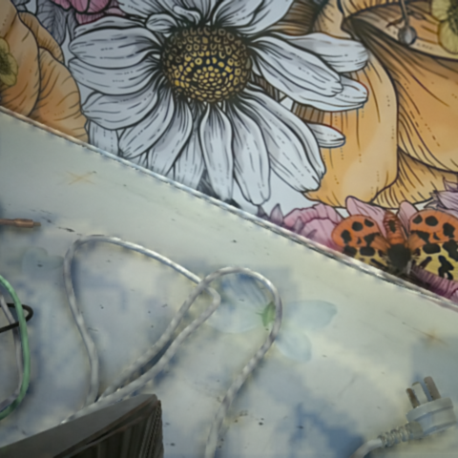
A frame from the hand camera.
lateral correction for the power strip cord located at column 107, row 398 (centimetres; use signs: + is right): -11.5
axial distance tip to the green charging cable located at column 26, row 382 (centimetres): 20.5
point column 368, row 449 side relative to gripper (left/right): right
forward end effector travel left to point column 350, row 297 (centimetres): 37.1
